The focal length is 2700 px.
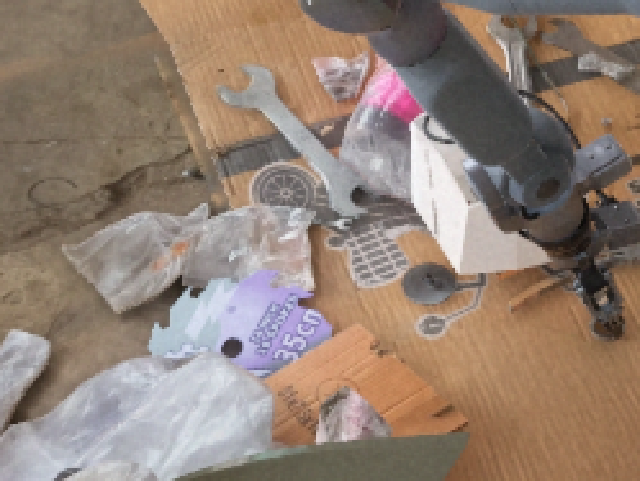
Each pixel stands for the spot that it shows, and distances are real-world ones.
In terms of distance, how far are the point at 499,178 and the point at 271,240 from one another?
45.5 cm

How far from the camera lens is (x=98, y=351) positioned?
295.8cm

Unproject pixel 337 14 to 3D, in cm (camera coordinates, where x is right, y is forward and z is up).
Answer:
(1.6, 235.2, 19.7)

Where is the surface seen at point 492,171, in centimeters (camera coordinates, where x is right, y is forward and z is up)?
(16.7, 262.1, 6.7)

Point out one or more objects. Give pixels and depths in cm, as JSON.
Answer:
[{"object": "clear bag", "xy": [122, 273], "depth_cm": 301.1}, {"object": "flat silver spanner", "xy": [337, 173], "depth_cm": 307.1}]

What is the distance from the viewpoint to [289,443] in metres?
2.80

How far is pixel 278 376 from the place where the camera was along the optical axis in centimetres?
286.5

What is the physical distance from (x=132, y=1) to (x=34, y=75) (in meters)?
0.17

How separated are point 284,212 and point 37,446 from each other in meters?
0.40

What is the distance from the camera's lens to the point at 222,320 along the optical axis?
9.680 ft

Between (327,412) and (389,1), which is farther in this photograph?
(327,412)

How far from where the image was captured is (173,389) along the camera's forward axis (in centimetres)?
280.5

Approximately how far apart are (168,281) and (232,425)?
0.29 metres

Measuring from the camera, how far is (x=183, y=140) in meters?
3.16

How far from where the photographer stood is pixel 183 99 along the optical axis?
321.0 centimetres

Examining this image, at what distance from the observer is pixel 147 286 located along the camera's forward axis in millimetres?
2987
